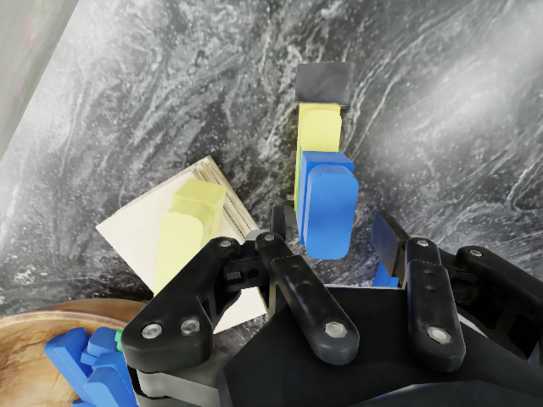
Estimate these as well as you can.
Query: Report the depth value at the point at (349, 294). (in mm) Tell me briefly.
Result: 92 millimeters from the camera.
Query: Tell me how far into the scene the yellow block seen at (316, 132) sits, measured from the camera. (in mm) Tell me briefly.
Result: The yellow block seen at (316, 132) sits about 212 millimeters away.
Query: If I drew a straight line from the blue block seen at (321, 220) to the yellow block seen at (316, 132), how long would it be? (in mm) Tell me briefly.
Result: Around 73 millimeters, point to point.
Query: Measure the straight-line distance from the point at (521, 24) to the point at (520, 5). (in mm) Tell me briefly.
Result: Estimated: 14 millimeters.
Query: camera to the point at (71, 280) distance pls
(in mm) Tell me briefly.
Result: Around 359 millimeters.
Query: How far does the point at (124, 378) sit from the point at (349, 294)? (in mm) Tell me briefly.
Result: About 382 millimeters, straight-line.
